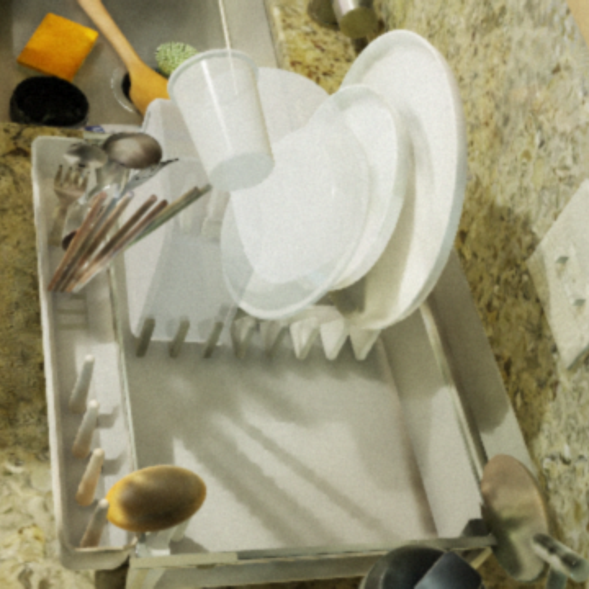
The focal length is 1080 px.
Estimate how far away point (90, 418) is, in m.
0.79
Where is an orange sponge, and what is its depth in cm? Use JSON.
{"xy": [46, 56], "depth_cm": 138.4}
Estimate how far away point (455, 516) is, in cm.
91.0
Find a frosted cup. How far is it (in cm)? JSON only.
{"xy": [218, 107], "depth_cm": 84.4}
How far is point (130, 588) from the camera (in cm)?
79.0
